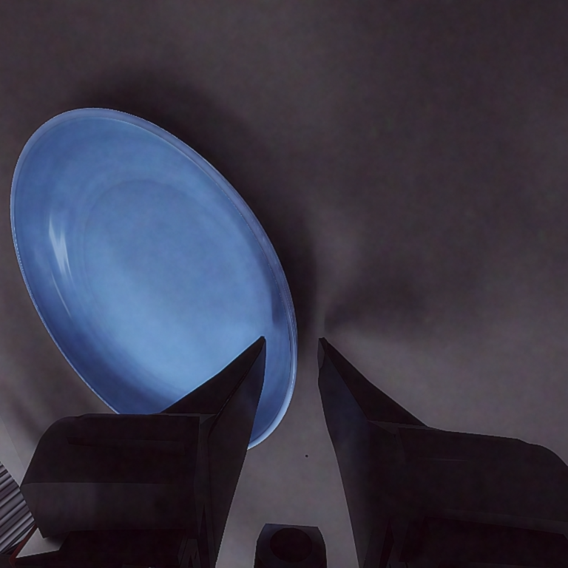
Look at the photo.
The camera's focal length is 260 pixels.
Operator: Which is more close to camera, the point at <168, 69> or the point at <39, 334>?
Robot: the point at <168, 69>
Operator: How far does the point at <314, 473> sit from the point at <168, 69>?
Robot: 24.1 cm
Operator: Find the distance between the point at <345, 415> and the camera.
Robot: 8.4 cm
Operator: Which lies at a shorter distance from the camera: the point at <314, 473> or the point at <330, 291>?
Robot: the point at <330, 291>
